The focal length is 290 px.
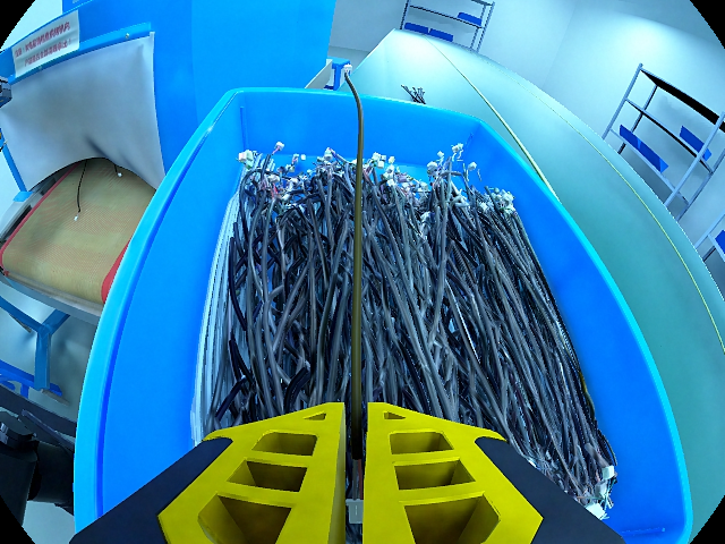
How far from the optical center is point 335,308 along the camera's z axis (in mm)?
147

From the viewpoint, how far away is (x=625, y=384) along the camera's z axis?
0.409ft

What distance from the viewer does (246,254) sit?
16.4cm

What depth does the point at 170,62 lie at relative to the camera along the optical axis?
22.2 centimetres

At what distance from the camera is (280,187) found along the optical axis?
0.726ft

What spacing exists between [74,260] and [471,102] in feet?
2.998

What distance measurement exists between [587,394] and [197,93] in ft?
1.544

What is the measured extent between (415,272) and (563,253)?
0.411 ft

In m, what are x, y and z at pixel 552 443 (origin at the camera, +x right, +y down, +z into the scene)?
(0.106, 0.096, 0.120)

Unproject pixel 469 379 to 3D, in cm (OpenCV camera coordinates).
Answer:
(5.6, 5.6, 13.9)

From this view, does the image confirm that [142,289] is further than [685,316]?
No

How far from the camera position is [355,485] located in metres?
0.065

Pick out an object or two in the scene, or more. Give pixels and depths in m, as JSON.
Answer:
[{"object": "dark olive-brown cable", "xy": [356, 367], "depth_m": 0.083}]

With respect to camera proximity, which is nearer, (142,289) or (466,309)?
(142,289)

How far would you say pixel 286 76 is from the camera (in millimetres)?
578

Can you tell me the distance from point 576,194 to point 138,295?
1.965 feet

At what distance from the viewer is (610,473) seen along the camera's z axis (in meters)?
0.073

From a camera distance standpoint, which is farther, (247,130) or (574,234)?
(247,130)
